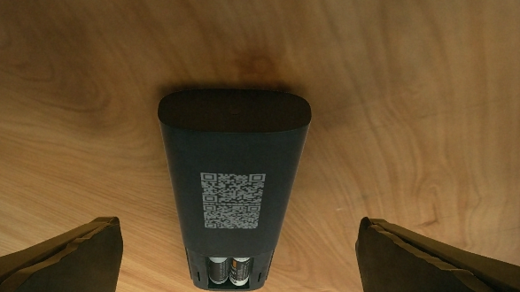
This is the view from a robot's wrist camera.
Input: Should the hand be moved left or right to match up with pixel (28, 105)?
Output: Left
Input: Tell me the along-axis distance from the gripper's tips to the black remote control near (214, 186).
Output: ~2.0 cm
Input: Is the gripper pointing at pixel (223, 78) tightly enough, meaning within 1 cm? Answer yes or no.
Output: No
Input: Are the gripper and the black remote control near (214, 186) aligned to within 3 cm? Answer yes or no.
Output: Yes
